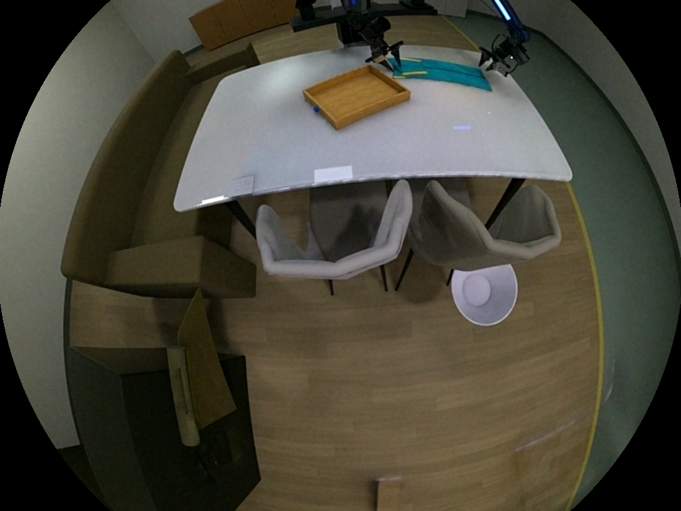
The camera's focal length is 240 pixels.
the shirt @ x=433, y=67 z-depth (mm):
686
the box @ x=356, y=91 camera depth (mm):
680
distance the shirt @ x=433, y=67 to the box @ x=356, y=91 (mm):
368
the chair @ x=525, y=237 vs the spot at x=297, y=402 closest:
chair @ x=525, y=237
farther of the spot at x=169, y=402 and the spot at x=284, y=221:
spot at x=284, y=221
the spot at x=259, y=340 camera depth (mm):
1243
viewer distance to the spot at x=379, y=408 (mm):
1063
